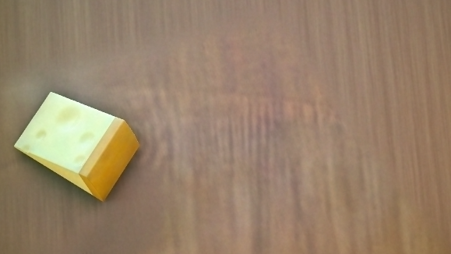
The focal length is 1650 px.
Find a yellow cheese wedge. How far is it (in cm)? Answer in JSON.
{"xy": [105, 142], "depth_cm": 86.0}
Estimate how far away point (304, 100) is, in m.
0.904
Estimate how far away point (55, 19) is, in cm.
91.0
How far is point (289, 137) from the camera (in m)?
0.898
